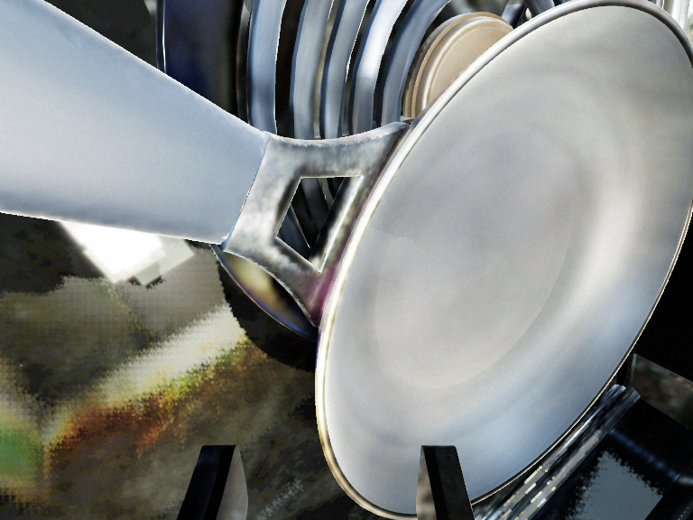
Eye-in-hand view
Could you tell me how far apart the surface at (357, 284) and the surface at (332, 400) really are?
roughly 4.1 cm
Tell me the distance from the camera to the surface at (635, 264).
roughly 21.6 cm
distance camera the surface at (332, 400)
roughly 13.6 cm
